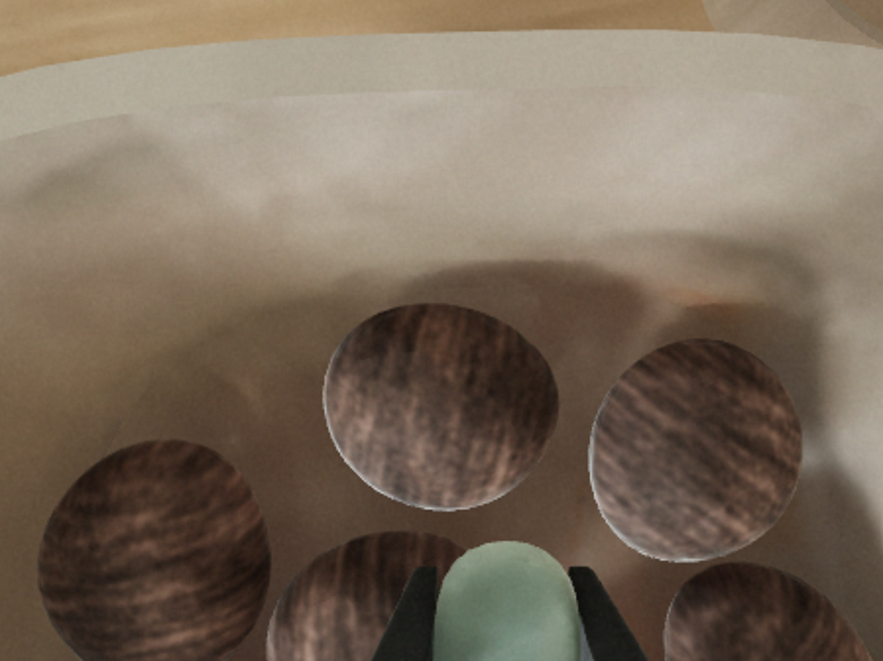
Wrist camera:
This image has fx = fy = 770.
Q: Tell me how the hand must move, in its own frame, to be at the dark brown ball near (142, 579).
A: left 0.063 m, down 0.020 m, forward 0.019 m
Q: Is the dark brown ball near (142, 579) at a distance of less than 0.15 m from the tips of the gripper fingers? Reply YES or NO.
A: YES
